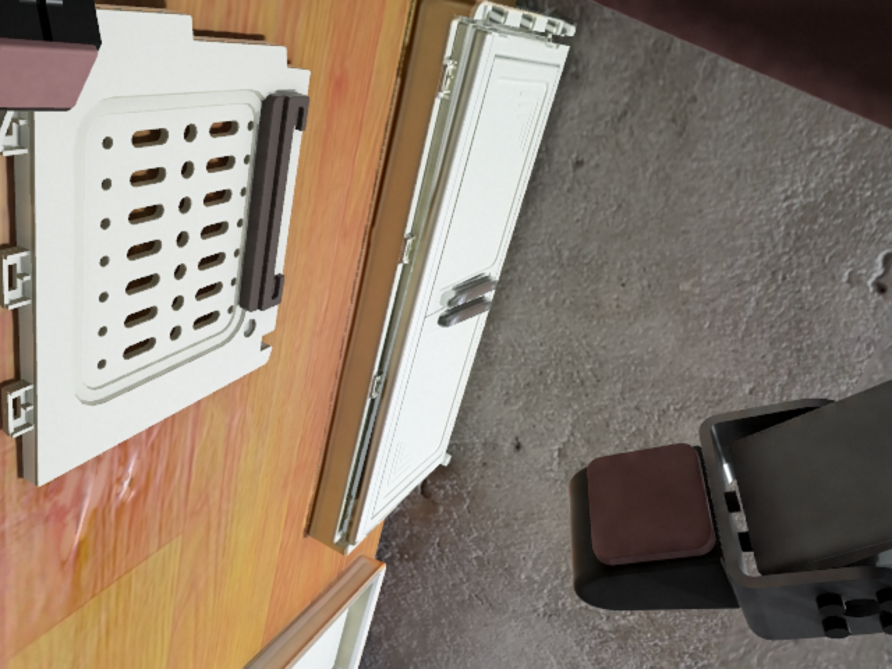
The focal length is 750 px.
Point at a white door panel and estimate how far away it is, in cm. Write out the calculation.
Position in the image: (431, 340)
Edges: (403, 498), (521, 36)
Size in pixels = sqrt((521 - 403)^2 + (498 - 36)^2) = 477 px
Physical size ≈ 44.0 cm
Depth = focal length * physical size / size in pixels = 750 * 44.0 / 477 = 69.2 cm
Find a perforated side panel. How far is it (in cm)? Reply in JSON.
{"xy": [159, 49], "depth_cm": 31.9}
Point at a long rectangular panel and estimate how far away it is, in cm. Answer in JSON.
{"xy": [455, 77], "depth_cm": 52.7}
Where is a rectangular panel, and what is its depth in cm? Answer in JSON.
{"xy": [328, 526], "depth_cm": 68.6}
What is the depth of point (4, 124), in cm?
23.6
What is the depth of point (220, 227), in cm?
41.4
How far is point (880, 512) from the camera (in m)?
0.115
